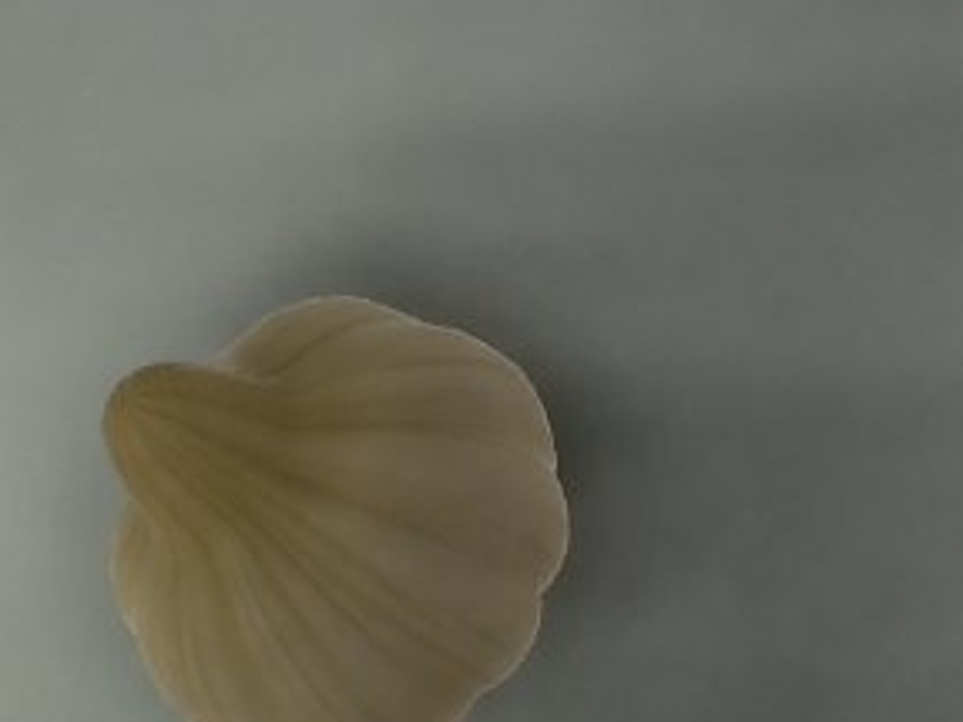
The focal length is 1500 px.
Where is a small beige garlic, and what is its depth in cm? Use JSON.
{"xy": [370, 552], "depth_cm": 12.7}
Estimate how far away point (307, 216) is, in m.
0.16
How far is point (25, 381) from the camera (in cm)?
16.6
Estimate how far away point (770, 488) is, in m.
0.17
